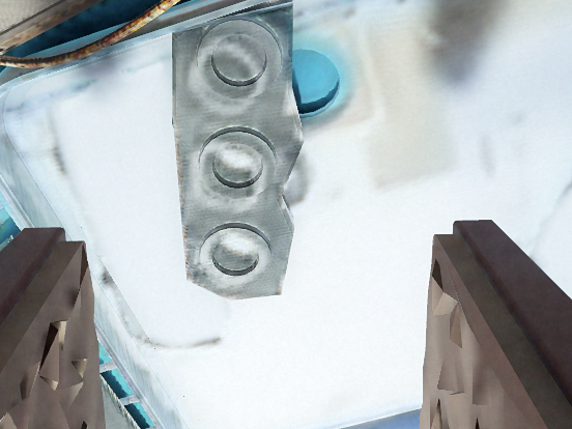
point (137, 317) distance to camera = 11.8 cm
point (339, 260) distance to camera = 11.3 cm
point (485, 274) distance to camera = 6.0 cm
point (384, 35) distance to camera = 9.5 cm
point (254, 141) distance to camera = 9.9 cm
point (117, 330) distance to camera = 11.6 cm
